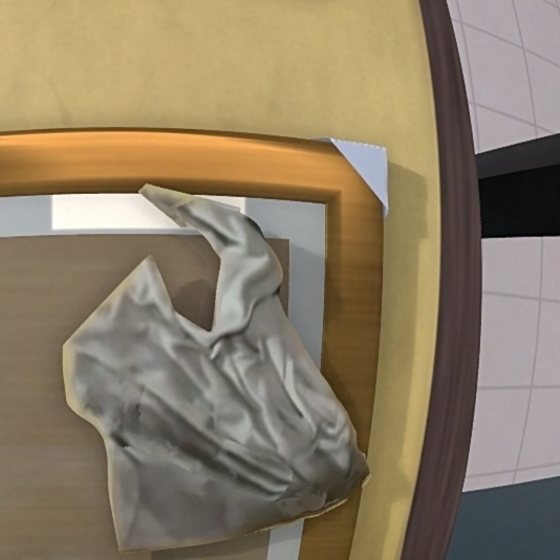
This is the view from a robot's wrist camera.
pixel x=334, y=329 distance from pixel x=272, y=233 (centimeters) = 5.7
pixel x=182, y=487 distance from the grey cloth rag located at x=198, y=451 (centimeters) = 2.0
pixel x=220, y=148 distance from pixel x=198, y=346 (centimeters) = 9.3
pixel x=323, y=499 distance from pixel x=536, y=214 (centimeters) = 68.0
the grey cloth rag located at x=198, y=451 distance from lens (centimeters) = 21.5
